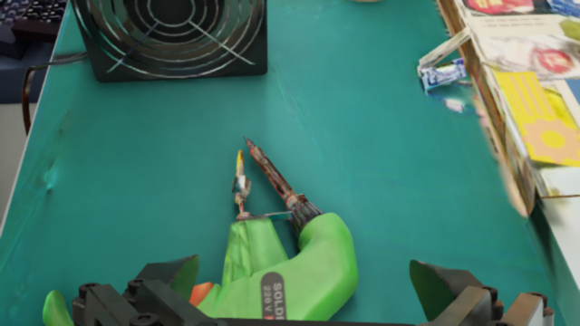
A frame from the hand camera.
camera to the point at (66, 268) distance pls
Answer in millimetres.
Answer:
It's about 293mm away.
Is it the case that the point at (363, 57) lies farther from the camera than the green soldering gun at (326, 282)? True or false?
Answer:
true
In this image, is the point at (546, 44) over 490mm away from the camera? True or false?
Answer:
false
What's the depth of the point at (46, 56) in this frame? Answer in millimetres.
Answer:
It's 1083mm away.
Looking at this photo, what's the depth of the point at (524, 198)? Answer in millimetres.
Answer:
The point at (524, 198) sits about 328mm away.
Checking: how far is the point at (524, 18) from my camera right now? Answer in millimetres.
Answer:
It's roughly 404mm from the lens.
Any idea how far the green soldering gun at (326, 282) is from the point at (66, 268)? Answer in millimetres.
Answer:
My estimate is 141mm.
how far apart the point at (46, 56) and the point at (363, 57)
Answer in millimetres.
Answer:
Around 873mm, point to point.
